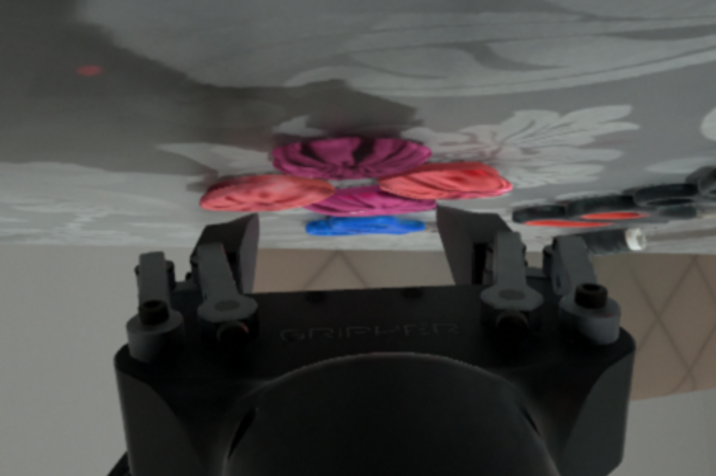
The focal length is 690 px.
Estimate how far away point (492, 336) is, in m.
0.125
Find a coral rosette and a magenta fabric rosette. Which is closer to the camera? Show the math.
Coral rosette: pixel (431, 181), depth ~ 24.5 cm
Magenta fabric rosette: pixel (383, 154), depth ~ 20.5 cm
Compare the depths: 20.5 < 24.5
Closer: magenta fabric rosette
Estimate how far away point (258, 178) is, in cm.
25.1
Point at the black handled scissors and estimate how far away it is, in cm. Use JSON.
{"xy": [706, 192], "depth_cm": 29.5}
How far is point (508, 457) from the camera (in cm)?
7.9
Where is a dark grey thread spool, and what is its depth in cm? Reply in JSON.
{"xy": [594, 244], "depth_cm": 49.0}
